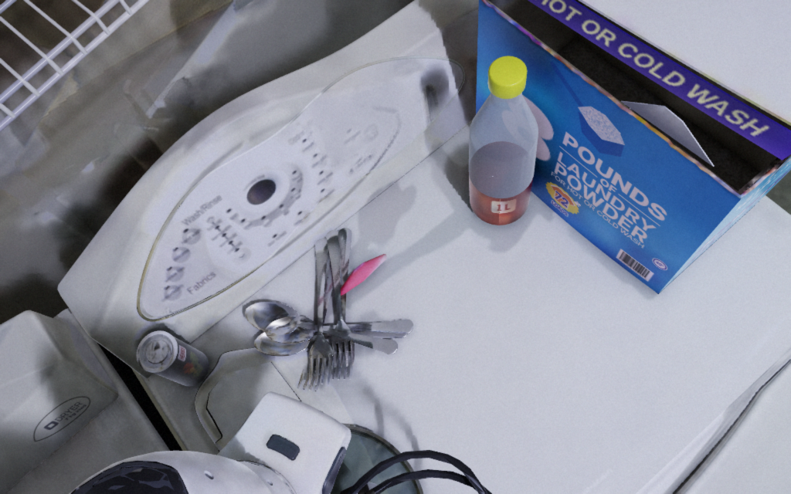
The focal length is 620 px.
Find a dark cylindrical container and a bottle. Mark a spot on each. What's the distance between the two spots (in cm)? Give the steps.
Dark cylindrical container: at (185, 363), depth ≈ 64.9 cm
Bottle: at (498, 175), depth ≈ 61.4 cm
Offset across the image ≈ 37.4 cm
Depth offset = 64.9 - 61.4 = 3.5 cm
Distance = sqrt(offset across the image^2 + depth offset^2) = sqrt(37.4^2 + 3.5^2) = 37.6 cm
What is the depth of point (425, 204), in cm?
75.0
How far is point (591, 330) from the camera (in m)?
0.669
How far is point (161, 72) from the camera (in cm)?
107.7
